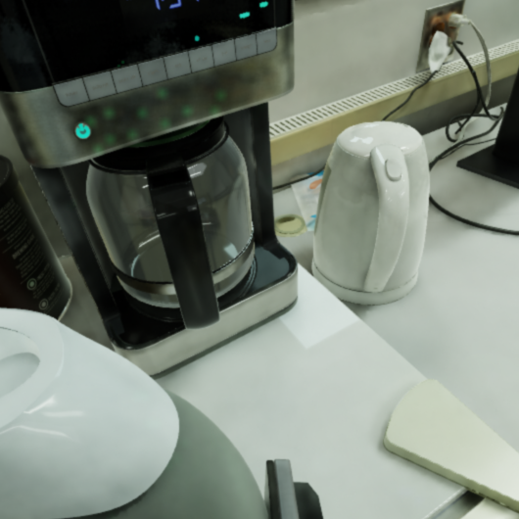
[request] How much more forward travel do the fingers need to be level with the white electric kettle seen at column 368, row 165?
[reply] roughly 40.4cm
[request] Left or right of the gripper: the white electric kettle seen at column 368, row 165?
[reply] right
[request] Is the white electric kettle seen at column 368, row 165 higher or lower than the gripper's aim point in the wrist camera, and by what distance?
[reply] up: 5.0cm
